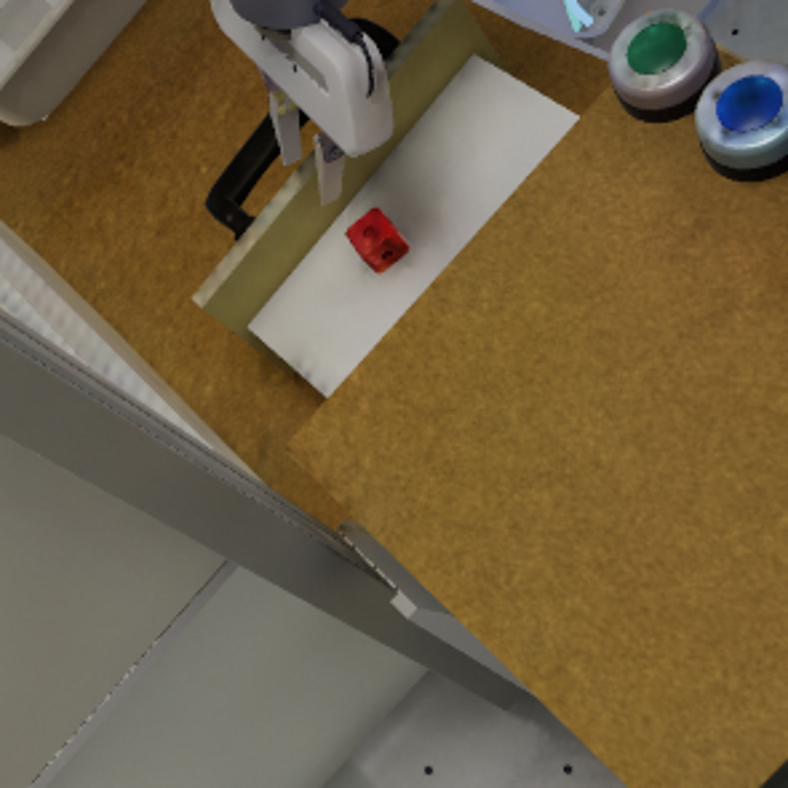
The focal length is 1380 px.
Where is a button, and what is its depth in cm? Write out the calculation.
Position in the image: (719, 148)
Opposite edges: (737, 64), (774, 175)
Size in the image = sqrt((774 - 737)^2 + (175 - 64)^2) = 117 px
Physical size: about 7.7 cm
Depth = focal length * physical size / size in the image = 1380 * 7.7 / 117 = 90.8 cm
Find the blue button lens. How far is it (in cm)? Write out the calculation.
Position in the image: (743, 105)
Opposite edges: (726, 128), (774, 80)
Size in the image = sqrt((774 - 726)^2 + (128 - 80)^2) = 68 px
Physical size: about 4.1 cm
Depth = focal length * physical size / size in the image = 1380 * 4.1 / 68 = 83.2 cm
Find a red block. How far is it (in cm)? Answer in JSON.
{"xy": [380, 241], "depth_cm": 113.3}
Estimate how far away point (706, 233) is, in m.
0.909
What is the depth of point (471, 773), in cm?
130.9
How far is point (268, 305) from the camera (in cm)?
121.9
